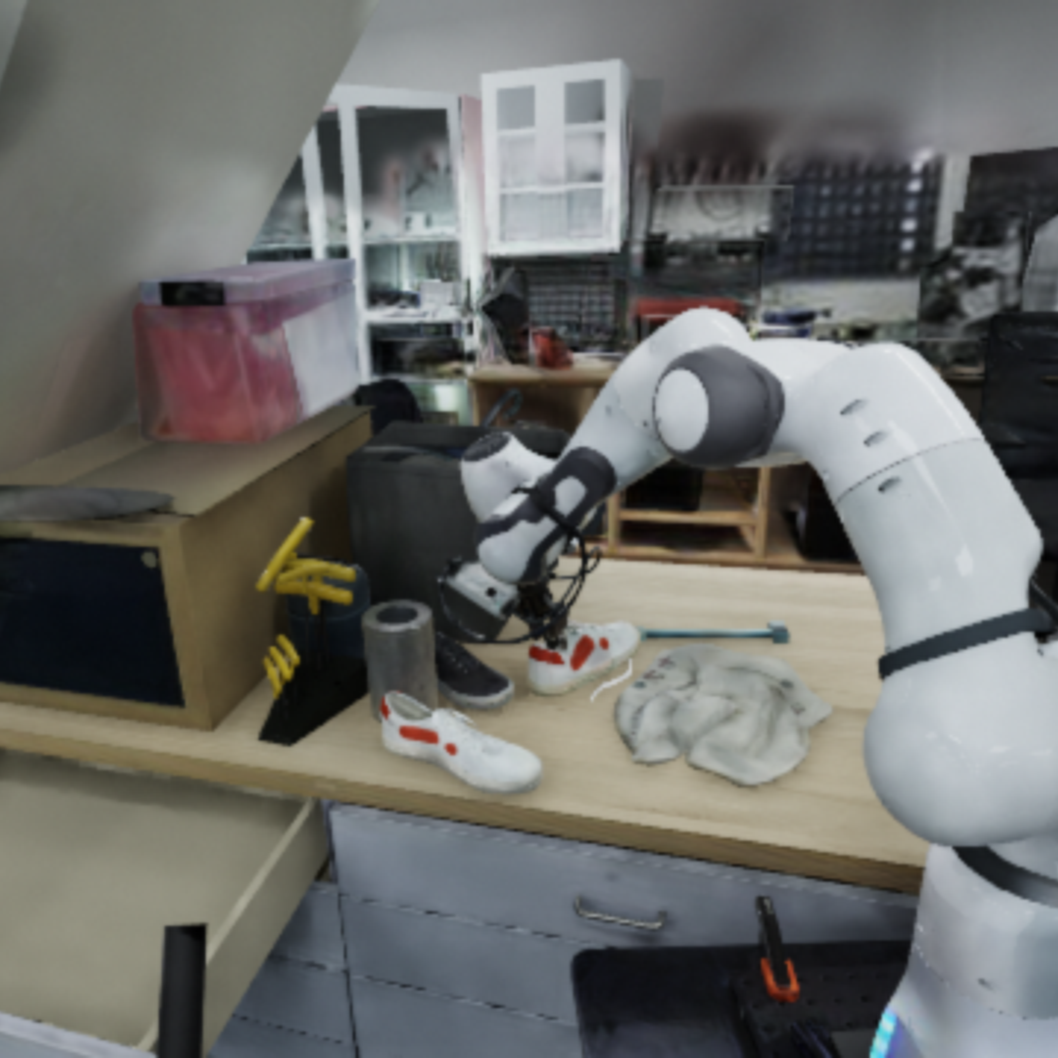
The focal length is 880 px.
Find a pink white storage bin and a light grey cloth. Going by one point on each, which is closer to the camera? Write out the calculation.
Pink white storage bin: pixel (248, 360), depth ≈ 149.3 cm
Light grey cloth: pixel (686, 697), depth ≈ 125.7 cm
Depths: 125.7 < 149.3
Closer to the camera: light grey cloth
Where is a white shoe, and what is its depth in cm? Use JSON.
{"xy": [548, 668], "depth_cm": 131.2}
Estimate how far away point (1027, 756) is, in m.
0.519
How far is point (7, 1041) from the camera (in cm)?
89.2
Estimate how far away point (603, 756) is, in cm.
118.0
